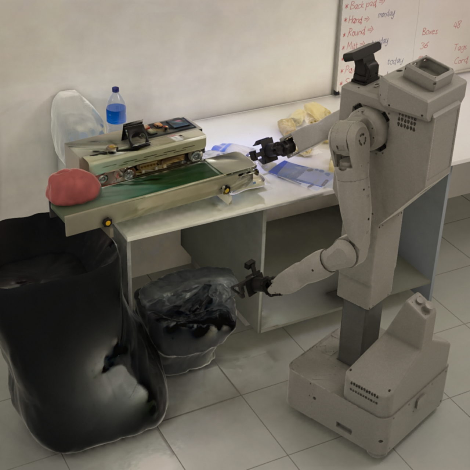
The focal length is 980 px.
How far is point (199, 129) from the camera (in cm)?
399.0
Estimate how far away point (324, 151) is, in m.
4.45
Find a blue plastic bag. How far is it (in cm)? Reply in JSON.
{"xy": [301, 171], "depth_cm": 425.1}
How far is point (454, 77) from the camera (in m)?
3.38
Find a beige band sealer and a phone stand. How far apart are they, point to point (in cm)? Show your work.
Beige band sealer: at (179, 142), depth ~ 389.3 cm
Phone stand: at (133, 127), depth ~ 383.7 cm
Offset in the image plane ~ 18.1 cm
Depth offset = 389.3 - 383.7 = 5.6 cm
Total distance = sqrt(offset in the image plane**2 + depth offset**2) = sqrt(18.1**2 + 5.6**2) = 18.9 cm
